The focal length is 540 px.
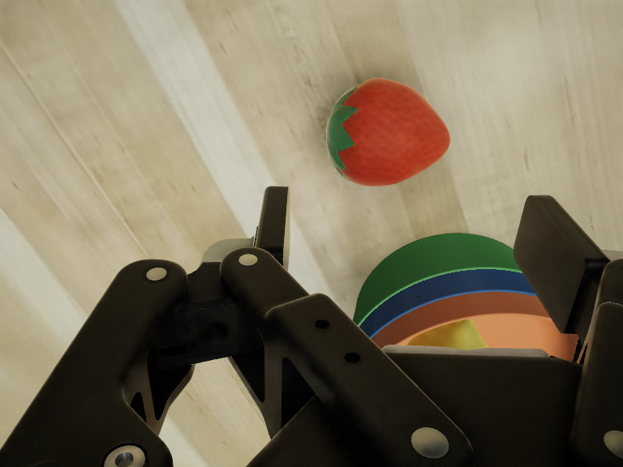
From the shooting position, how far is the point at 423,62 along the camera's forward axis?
23.1 centimetres

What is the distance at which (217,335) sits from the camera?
11.4 cm

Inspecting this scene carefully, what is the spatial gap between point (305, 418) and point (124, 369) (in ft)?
0.098

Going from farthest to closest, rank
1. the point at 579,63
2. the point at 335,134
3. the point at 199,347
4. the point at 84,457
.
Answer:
the point at 579,63 → the point at 335,134 → the point at 199,347 → the point at 84,457

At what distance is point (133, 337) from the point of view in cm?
9.2

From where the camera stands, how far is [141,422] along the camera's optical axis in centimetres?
7.7

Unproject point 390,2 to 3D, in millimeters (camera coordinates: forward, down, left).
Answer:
(219, -94, -32)

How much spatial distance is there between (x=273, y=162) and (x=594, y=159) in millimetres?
150

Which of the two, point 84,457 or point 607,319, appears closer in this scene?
point 84,457

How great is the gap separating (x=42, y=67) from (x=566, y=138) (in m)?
0.235

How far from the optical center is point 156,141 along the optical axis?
250 mm

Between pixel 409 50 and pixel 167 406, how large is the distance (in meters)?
0.178

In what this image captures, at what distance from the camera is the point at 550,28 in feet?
0.732

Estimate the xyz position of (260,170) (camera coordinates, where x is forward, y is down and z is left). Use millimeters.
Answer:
(256, -30, 24)

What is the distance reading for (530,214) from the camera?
0.504ft

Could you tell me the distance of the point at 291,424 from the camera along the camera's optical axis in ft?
0.268
